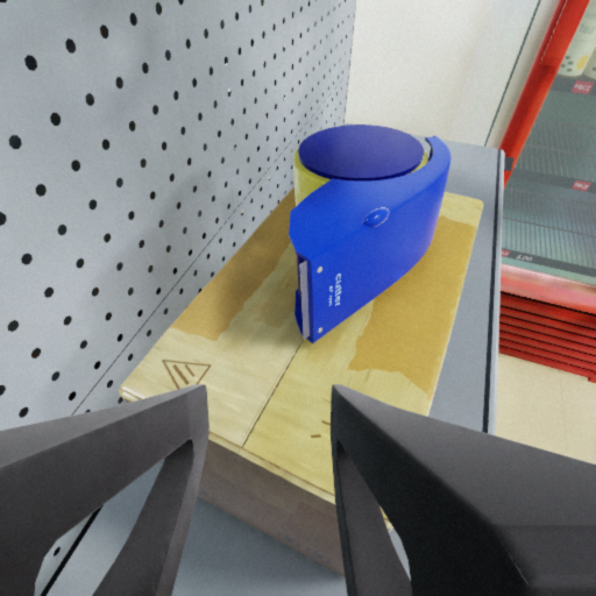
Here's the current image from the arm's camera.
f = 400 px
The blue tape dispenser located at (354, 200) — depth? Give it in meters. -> Roughly 0.209 meters from the viewpoint.
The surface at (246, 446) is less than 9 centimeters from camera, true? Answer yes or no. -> No
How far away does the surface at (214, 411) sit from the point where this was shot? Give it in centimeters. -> It's 19.5 centimeters away.
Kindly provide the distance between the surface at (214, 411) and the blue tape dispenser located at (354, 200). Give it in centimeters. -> It's about 12.9 centimeters.
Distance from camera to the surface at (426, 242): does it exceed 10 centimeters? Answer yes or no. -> Yes
